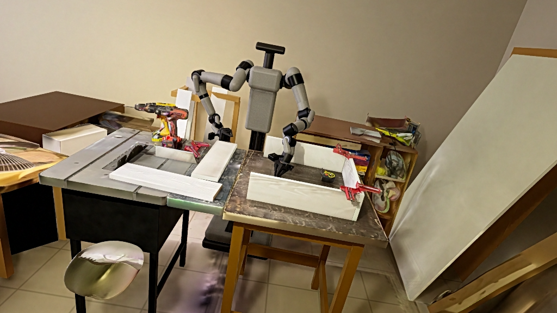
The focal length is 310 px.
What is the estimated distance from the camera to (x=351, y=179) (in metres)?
1.533

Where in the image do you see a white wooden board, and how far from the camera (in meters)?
(330, 199), 1.315 meters

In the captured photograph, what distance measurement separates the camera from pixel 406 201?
111.22 inches

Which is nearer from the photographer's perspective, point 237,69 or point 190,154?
point 190,154

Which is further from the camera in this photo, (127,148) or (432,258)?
(432,258)

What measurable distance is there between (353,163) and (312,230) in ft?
1.701

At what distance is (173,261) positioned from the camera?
184.9 cm

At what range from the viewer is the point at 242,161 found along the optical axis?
1.723 m

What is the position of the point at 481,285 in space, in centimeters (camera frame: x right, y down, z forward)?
(120.4, 76.5, 184.2)

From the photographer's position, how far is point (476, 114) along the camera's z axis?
239.1 cm

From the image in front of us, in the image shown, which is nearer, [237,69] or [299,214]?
[299,214]

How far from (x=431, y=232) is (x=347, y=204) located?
1.340 m

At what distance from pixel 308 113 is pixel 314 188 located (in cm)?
62.0

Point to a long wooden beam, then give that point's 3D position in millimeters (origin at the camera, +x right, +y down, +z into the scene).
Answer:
[508,270], at (1316, 654, 1770)

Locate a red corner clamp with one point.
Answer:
[194, 148]

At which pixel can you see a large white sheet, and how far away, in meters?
(494, 145), 2.058 meters

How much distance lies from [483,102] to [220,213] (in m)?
2.208

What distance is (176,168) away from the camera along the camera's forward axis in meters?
1.497

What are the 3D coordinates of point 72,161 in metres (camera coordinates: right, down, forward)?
(-0.922, 0.021, 1.384)

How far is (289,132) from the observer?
5.121 ft

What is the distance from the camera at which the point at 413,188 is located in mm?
2806
